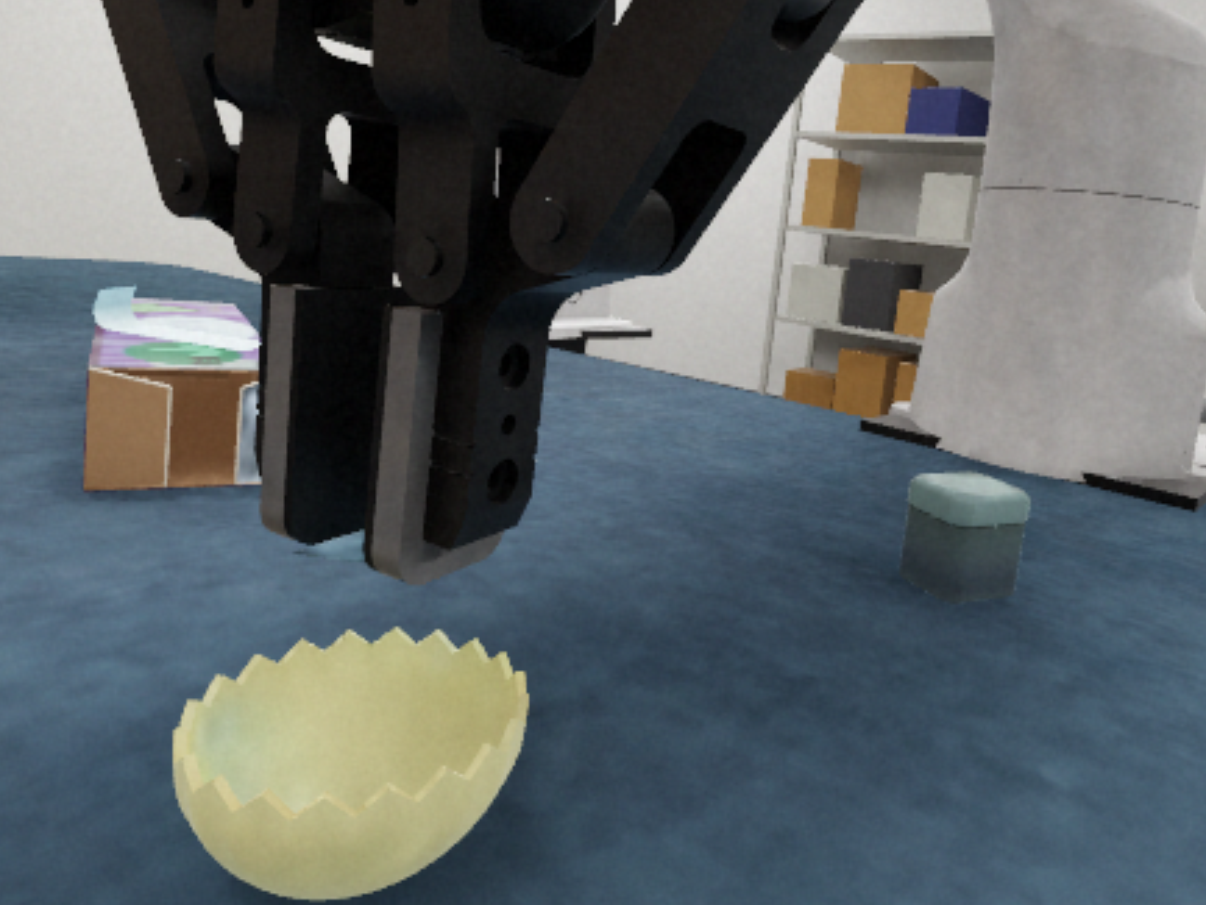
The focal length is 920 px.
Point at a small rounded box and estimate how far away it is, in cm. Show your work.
Location: (973, 552)
Endpoints: (956, 604), (972, 473)
Size in pixels = √((972 − 956)² + (604 − 473)²) = 132 px
Actual size ≈ 4.1 cm
Distance from the camera = focal length × actual size ÷ size in pixels = 920 × 4.1 ÷ 132 = 28.6 cm
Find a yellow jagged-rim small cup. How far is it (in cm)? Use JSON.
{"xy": [419, 772], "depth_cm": 15.0}
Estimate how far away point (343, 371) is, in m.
0.135
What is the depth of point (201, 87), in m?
0.138
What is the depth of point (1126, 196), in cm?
45.6
